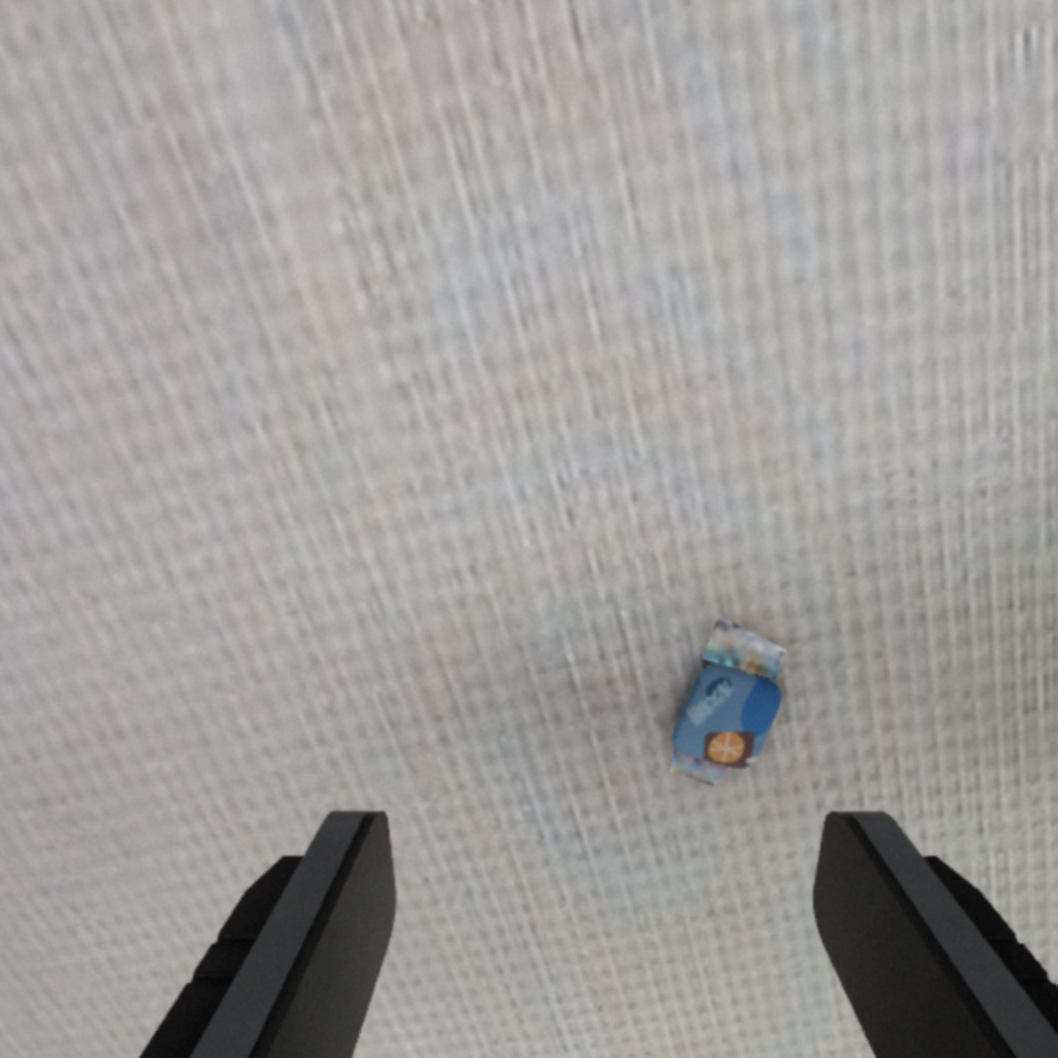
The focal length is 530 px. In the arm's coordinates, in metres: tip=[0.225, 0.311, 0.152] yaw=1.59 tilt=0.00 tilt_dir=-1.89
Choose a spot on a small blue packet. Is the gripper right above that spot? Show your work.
Small blue packet: pixel (717, 715)
Going straight down, the gripper lands at: (583, 568)
Offset right in the image ≈ 0.051 m
Offset up in the image ≈ -0.057 m
Image right, in the arm's axes = (cos(yaw), sin(yaw)) = (cos(1.59), sin(1.59)) = (-0.019, 1.000)
Image up, in the arm's axes = (-sin(yaw), cos(yaw)) = (-1.000, -0.019)
Move = offset right · image right + offset up · image up = 0.051 · (-0.019, 1.000) + (-0.057) · (-1.000, -0.019) = (0.056, 0.052) m
Target = tip + move = (0.225, 0.311) + (0.056, 0.052) = (0.281, 0.363) m
Distance to move = √(0.056² + 0.052²) = 0.076 m
Lined up (within 0.02 m)? 0.076 ≥ 0.02, so no
